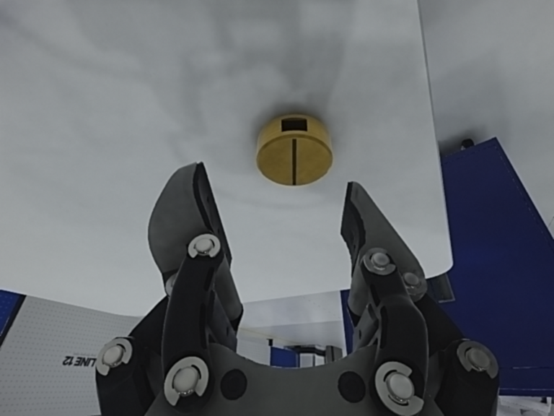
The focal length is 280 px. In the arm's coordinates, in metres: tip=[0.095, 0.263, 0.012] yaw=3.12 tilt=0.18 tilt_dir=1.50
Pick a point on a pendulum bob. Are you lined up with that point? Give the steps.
Pendulum bob: at (287, 136)
Where the gripper would land: (286, 154)
Error right in the picture ≈ 0.001 m
Error up in the picture ≈ 0.011 m
Picture right, in the arm's axes = (cos(yaw), sin(yaw)) = (cos(3.12), sin(3.12)) = (-1.000, 0.022)
Picture up, in the arm's axes = (-sin(yaw), cos(yaw)) = (-0.022, -1.000)
Move = error right * picture right + error up * picture up = 0.001 * (-1.000, 0.022) + 0.011 * (-0.022, -1.000) = (-0.001, -0.011) m
Goal = tip + move = (0.095, 0.263) + (-0.001, -0.011) = (0.094, 0.252) m
Length of the move = sqrt((-0.001)^2 + (-0.011)^2) = 0.011 m
Lined up (within 0.02 m)? 0.011 < 0.02, so yes
